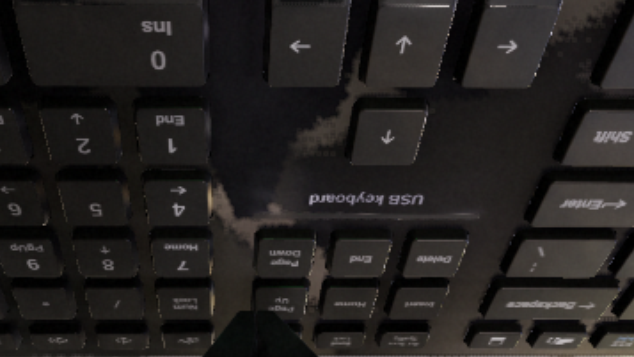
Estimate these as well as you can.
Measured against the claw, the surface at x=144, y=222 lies left.
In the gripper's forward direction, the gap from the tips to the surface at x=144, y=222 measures 1.5 cm.
